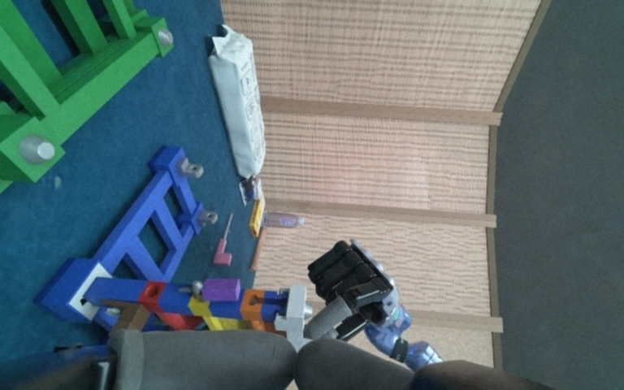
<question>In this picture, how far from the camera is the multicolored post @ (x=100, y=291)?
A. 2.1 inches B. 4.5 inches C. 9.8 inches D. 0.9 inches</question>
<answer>C.</answer>
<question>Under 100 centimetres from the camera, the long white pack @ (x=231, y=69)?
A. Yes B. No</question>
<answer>A.</answer>
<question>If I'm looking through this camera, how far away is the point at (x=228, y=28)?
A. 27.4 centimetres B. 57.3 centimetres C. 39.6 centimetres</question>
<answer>B.</answer>
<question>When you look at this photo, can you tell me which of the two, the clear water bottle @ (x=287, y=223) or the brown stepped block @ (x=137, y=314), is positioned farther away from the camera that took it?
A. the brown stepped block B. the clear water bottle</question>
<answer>B.</answer>
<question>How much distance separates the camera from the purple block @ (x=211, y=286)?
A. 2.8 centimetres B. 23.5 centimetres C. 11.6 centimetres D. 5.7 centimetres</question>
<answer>B.</answer>
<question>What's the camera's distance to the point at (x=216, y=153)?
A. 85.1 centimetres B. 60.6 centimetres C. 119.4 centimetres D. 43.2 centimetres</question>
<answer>B.</answer>
